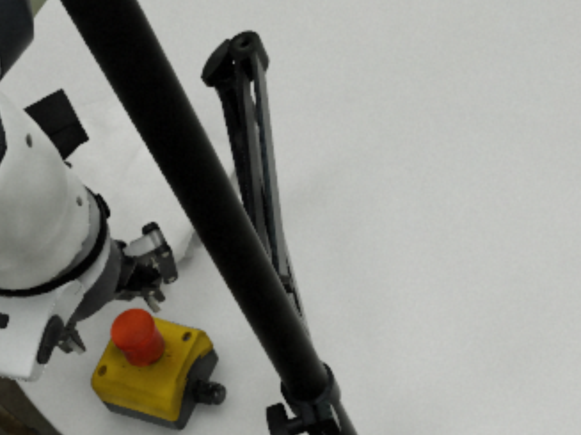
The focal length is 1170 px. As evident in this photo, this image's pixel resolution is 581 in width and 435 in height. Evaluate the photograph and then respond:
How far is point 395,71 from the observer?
3.728ft

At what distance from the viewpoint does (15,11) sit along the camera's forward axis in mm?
662

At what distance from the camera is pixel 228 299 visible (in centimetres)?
103.4

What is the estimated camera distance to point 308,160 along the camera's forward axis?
1.101 meters

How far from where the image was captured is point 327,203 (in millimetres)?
1067

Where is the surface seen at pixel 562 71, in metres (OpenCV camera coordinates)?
(0.246, -0.132, 1.084)

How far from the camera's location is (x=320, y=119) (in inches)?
44.33

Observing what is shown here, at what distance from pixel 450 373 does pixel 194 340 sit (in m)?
0.208

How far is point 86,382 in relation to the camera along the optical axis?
1.021 meters

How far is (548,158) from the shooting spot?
103.3 cm

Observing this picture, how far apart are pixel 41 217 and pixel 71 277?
71 mm

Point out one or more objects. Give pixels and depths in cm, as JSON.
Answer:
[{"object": "emergency stop button", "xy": [143, 387], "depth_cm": 93.1}]

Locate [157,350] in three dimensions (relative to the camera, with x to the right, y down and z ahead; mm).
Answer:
(-107, 107, 935)
